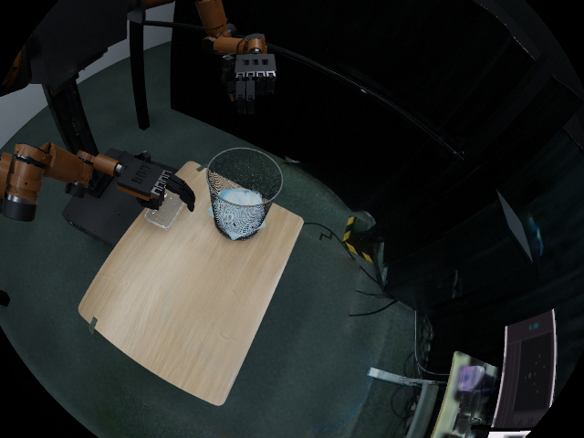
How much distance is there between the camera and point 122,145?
1.50 m

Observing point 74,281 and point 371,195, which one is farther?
point 371,195

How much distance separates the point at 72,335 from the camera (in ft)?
2.40

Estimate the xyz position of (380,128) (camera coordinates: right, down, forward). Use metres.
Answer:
(0.599, -0.611, 1.315)

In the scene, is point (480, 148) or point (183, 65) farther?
point (183, 65)

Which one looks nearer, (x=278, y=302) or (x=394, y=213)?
(x=278, y=302)

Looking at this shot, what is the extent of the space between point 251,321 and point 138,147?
5.874ft

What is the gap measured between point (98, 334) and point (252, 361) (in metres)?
0.98

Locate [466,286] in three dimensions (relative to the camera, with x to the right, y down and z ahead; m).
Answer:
(1.127, 0.433, 1.062)

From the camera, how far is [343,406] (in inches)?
41.68

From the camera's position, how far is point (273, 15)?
38.44 inches

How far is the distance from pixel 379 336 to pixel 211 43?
205.1 centimetres

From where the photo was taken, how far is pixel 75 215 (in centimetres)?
76.3

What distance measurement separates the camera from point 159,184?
1.916 ft

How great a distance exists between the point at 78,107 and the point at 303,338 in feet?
5.67

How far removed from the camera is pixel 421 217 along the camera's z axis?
140.2 cm

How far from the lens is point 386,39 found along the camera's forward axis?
0.90 m

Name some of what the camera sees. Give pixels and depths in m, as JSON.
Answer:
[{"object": "dark grey mesh trash bin", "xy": [215, 197], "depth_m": 0.591}]
